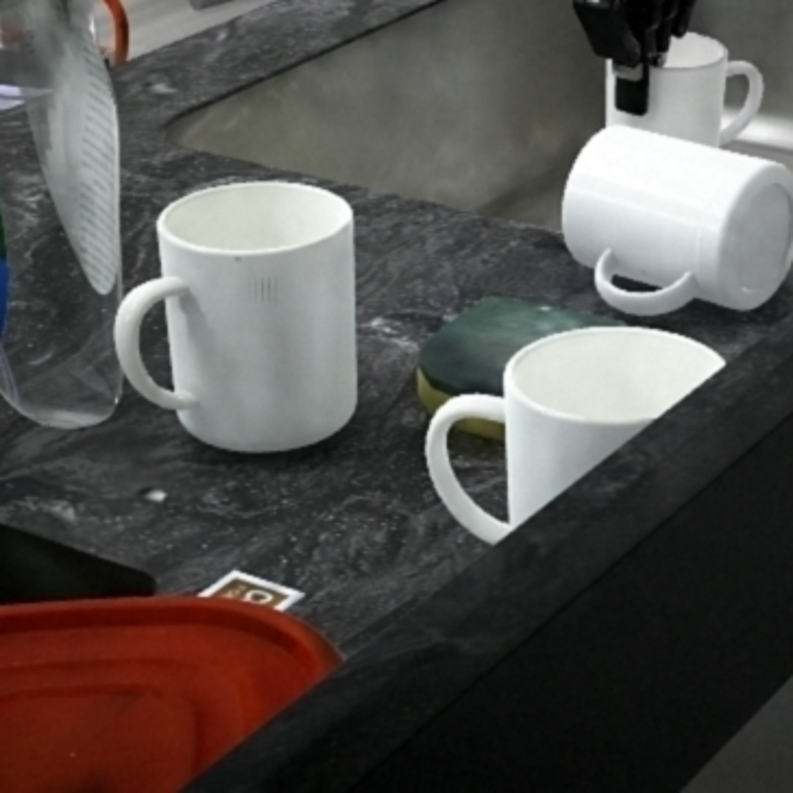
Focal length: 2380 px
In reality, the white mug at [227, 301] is 9.6 cm wide.
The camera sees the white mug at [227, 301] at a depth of 91.9 cm.
